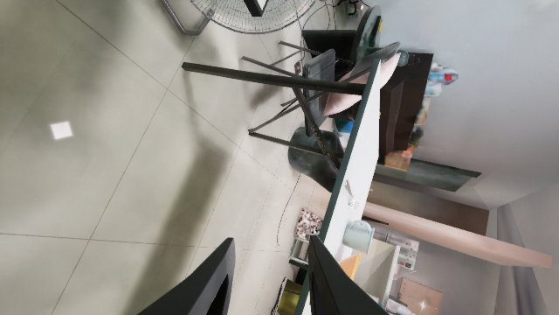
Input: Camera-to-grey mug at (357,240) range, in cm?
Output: 79.7cm
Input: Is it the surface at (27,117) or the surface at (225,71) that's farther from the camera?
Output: the surface at (225,71)
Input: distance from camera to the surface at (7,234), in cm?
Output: 67.0cm
